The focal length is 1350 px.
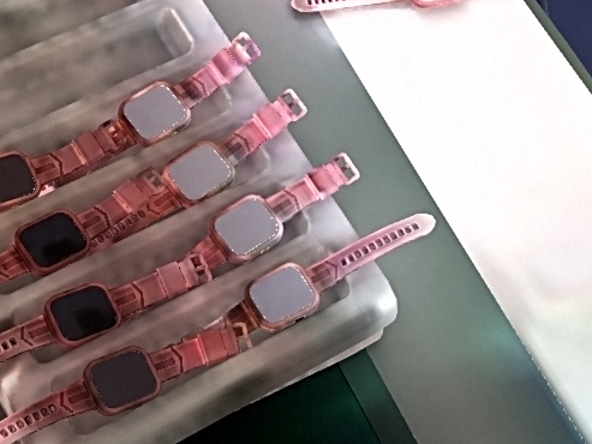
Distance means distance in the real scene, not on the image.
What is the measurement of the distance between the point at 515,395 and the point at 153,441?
0.309 meters

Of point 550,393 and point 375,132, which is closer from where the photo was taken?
point 550,393

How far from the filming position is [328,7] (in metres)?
1.223

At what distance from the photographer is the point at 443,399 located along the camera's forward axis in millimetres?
1090

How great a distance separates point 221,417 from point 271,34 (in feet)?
1.229

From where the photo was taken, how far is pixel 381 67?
1210 mm

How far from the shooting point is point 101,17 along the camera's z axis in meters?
1.117

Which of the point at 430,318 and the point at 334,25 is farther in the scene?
the point at 334,25

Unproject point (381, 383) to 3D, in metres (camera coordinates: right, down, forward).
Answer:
(0.068, 0.129, 1.075)

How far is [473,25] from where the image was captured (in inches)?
49.05

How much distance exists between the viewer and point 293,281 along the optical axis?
1041mm

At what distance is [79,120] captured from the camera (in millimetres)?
1082

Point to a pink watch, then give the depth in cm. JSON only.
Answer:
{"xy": [195, 172], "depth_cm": 107.4}

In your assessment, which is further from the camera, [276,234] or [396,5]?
[396,5]

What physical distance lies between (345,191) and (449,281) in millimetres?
117

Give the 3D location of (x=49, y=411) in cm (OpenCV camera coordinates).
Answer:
(-17.5, 13.5, 96.6)

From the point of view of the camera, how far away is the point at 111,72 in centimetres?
112.2

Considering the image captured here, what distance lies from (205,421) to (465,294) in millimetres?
262
